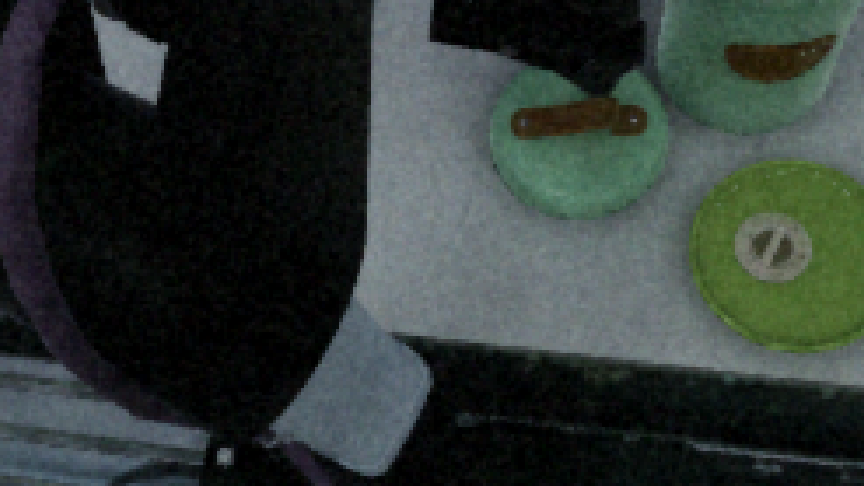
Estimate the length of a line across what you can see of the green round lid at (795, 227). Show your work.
True size ≈ 11.6 cm
Endpoints: (795, 160), (795, 353)
Size in the image = 353 − 160 = 193 px
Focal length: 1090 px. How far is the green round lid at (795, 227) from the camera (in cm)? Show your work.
Distance from the camera = focal length × true size / size in the image = 1090 × 11.6 / 193 = 65.5 cm
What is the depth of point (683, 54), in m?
0.634
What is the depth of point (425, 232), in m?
0.677
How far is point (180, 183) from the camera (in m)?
0.214
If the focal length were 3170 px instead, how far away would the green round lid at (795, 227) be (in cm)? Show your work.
Distance from the camera = focal length × true size / size in the image = 3170 × 11.6 / 193 = 190.5 cm
